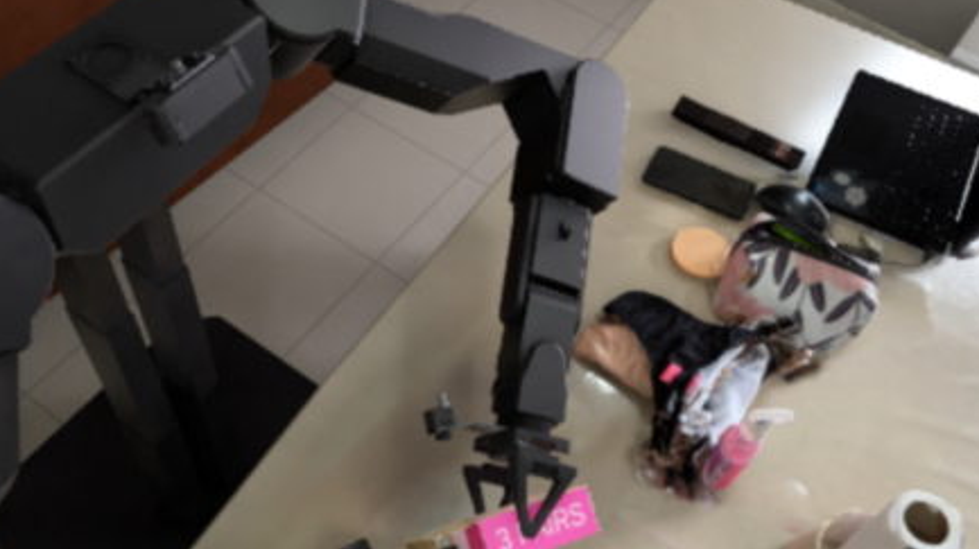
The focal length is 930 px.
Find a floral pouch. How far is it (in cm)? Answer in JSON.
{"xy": [778, 274], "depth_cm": 122.8}
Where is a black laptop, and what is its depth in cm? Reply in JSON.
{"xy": [894, 166], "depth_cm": 145.5}
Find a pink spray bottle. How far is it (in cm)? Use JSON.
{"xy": [742, 450], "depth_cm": 107.0}
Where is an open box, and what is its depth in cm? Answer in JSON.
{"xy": [494, 534], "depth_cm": 86.8}
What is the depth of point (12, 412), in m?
0.791
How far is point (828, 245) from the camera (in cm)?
124.5
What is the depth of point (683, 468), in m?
1.123
